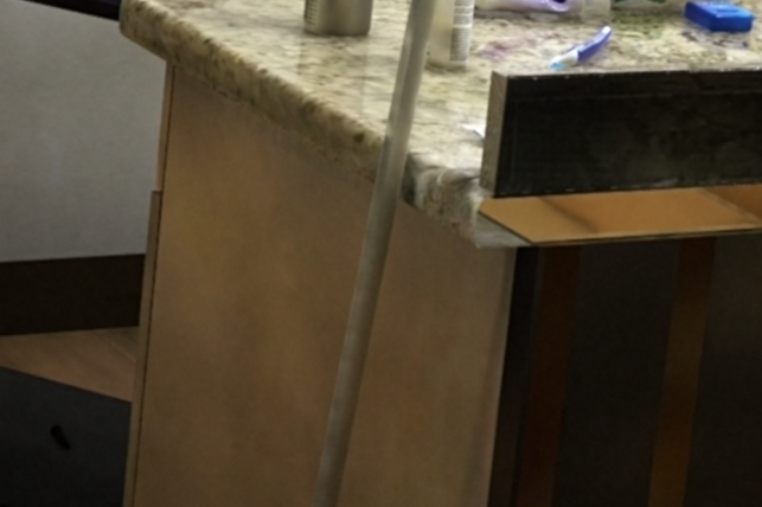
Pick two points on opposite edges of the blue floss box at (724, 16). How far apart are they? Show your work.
True size ~ 5.9 cm
Opposite edges: (684, 16), (753, 16)
Size in the image = 753 - 684 = 69 px
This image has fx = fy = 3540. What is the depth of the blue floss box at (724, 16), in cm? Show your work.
Depth = focal length * true size / size in the image = 3540 * 5.9 / 69 = 302.7 cm
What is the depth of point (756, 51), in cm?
280.9
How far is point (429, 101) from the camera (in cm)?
252.7
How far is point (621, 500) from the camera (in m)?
2.42
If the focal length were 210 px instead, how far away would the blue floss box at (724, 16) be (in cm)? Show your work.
Depth = focal length * true size / size in the image = 210 * 5.9 / 69 = 18.0 cm
